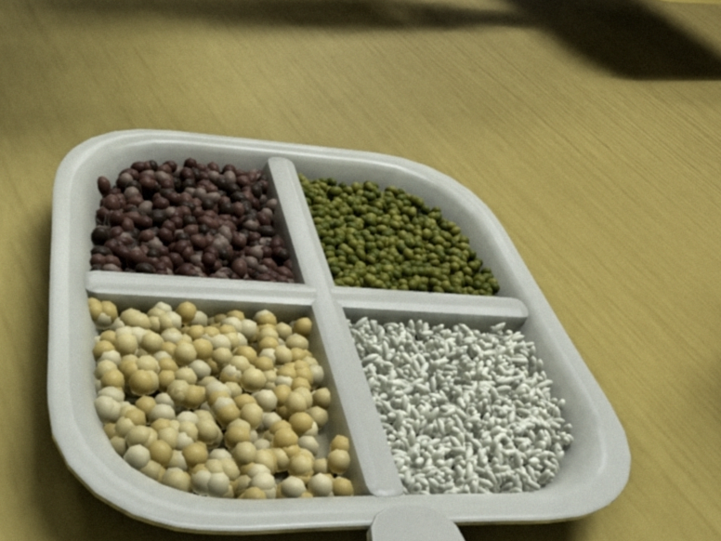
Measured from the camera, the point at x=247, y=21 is 47.9 cm away.
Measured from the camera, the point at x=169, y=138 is 32.6 cm away.
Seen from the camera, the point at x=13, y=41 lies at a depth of 39.7 cm.
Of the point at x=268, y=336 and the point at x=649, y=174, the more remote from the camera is the point at x=649, y=174.
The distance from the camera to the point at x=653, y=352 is 34.9 cm.
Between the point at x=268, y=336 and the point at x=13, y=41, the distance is 21.2 cm.
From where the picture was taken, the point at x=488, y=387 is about 28.0 cm away.
